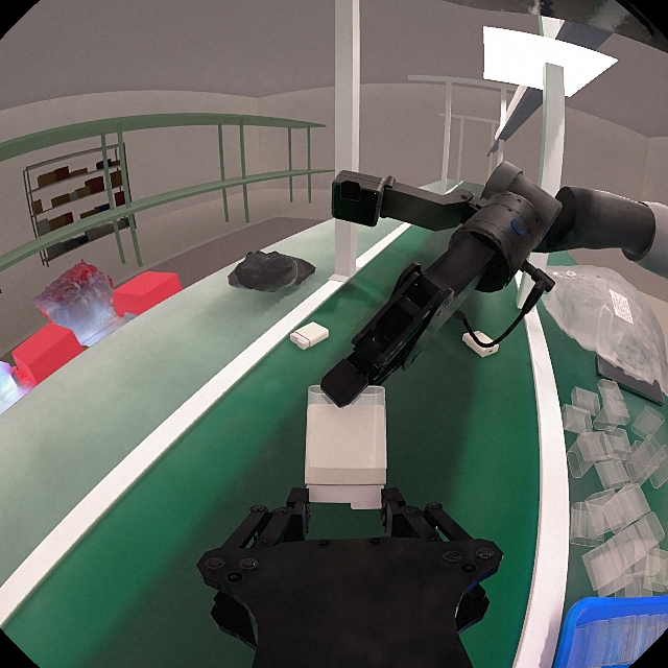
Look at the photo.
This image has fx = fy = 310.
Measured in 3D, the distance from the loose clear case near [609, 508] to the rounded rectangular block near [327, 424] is 30.6 centimetres.
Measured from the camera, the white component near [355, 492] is 13.3 centimetres away.
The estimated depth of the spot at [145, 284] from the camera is 134.6 centimetres.
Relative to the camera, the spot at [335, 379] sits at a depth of 15.1 centimetres.
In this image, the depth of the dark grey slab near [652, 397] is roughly 31.8 centimetres.
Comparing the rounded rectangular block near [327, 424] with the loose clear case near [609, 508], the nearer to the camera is the rounded rectangular block.
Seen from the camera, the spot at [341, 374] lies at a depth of 15.2 centimetres.
